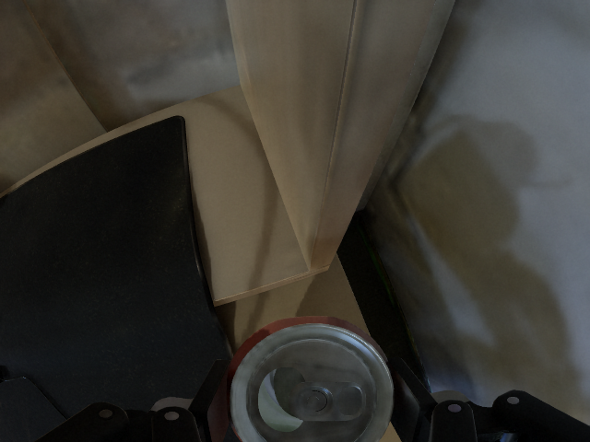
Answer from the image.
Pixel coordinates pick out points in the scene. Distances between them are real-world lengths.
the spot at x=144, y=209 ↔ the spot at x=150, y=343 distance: 123 millimeters
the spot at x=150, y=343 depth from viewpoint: 199 millimeters
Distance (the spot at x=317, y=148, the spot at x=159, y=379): 230 millimeters
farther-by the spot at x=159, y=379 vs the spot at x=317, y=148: 102 millimeters
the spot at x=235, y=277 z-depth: 217 millimeters
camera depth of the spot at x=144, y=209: 236 millimeters
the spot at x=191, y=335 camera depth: 204 millimeters
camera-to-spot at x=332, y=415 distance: 74 millimeters
